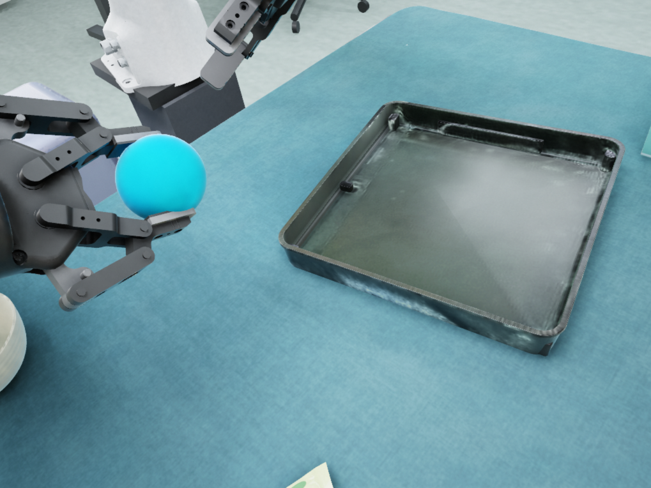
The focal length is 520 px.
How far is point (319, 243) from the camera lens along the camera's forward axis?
56.2 cm

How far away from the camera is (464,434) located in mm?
405

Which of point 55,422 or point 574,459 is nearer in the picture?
point 574,459

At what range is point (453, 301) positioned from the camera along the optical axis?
446mm

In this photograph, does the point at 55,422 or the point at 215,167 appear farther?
the point at 215,167

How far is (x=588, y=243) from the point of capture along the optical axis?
46.8 centimetres

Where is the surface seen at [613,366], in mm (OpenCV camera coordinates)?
(237, 101, 426)

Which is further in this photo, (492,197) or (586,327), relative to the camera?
(492,197)

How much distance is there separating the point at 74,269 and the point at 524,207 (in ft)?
1.46

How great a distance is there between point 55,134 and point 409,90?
1.718 feet

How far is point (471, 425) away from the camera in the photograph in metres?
0.41

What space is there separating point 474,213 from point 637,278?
16.4 centimetres

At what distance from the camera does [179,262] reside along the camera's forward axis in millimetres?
575

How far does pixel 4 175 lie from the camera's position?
298 mm

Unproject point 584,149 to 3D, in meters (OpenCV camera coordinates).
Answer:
(0.293, -0.106, 0.584)

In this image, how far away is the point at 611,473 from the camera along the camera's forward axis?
373 millimetres

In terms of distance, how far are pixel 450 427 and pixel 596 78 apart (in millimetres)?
545
